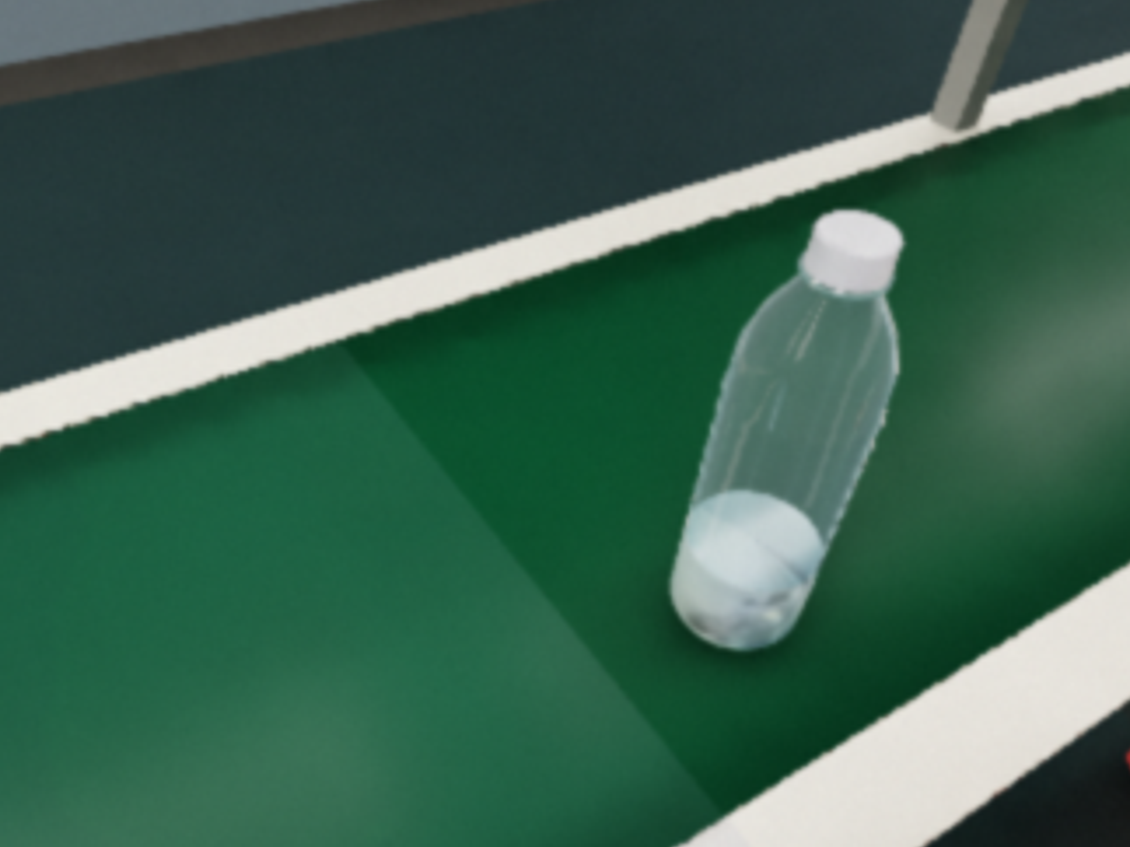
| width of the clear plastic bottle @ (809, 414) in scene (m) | 0.062 |
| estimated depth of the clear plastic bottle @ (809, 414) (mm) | 355 |
